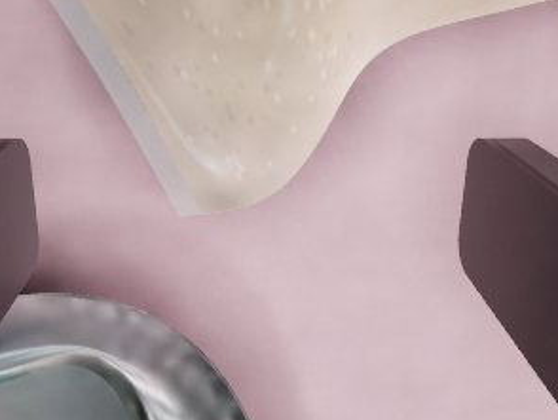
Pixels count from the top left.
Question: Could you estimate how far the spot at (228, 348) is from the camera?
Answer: ~14 centimetres.

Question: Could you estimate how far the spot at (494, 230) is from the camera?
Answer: ~9 centimetres.

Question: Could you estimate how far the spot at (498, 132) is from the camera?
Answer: ~12 centimetres.

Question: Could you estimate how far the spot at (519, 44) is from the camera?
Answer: ~12 centimetres.

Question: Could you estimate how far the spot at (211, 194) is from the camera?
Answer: ~12 centimetres.

